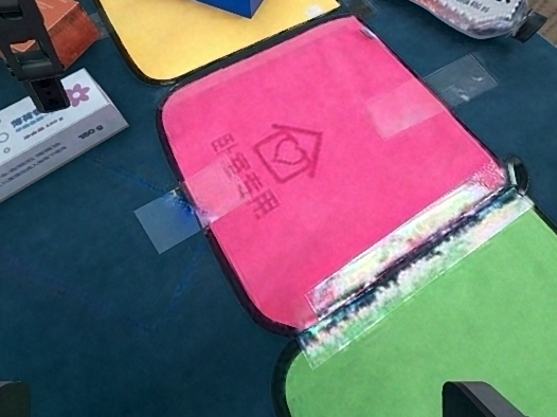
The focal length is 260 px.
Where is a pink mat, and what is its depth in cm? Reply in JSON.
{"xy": [292, 181], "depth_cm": 26.6}
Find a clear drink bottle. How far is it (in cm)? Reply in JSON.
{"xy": [500, 5], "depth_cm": 29.2}
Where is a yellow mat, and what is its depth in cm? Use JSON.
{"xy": [178, 36], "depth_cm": 33.9}
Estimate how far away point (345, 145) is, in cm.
28.1
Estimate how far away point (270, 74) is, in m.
0.32
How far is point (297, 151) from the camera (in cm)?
27.8
